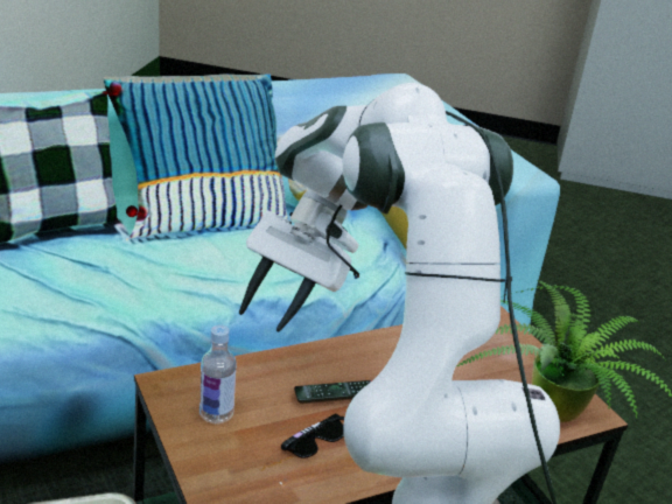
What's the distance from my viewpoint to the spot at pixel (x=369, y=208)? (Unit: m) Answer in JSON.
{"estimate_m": 2.54}

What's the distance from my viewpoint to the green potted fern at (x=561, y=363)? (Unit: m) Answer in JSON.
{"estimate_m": 1.63}

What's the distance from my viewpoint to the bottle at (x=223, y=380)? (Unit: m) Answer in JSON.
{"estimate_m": 1.56}

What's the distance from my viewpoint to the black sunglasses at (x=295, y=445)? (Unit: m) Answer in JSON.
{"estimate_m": 1.58}

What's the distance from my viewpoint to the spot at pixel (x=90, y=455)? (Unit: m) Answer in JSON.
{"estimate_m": 2.14}

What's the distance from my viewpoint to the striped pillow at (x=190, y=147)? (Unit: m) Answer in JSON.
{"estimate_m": 2.24}

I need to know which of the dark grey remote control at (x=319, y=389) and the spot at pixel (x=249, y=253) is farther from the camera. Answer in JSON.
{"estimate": "spot at pixel (x=249, y=253)"}

